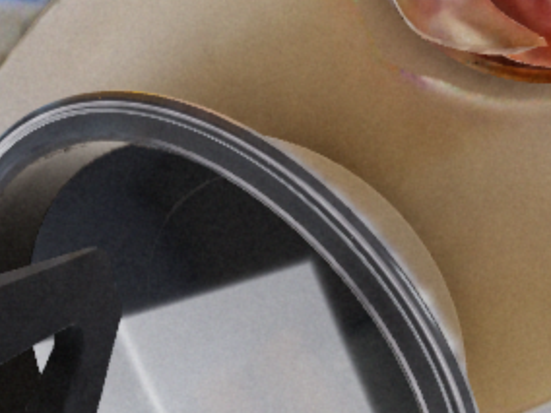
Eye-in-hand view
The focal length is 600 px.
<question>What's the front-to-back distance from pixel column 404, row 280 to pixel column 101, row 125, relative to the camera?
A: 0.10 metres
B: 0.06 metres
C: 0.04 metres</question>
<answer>C</answer>
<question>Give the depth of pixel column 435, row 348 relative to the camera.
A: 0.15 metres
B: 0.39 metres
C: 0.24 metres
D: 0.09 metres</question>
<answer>A</answer>
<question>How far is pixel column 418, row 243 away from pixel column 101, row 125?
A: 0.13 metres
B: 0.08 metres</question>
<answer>A</answer>
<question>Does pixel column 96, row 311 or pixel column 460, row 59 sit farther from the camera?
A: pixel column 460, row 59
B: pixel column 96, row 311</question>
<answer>A</answer>
